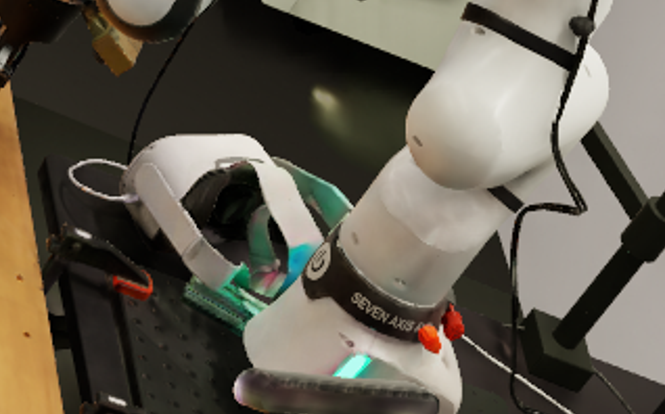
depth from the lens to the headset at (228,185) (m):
4.5
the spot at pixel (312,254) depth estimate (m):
4.4
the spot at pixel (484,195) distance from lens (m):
4.2
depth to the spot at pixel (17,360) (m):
4.2
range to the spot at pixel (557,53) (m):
4.1
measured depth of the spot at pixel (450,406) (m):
4.3
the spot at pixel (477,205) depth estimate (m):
4.2
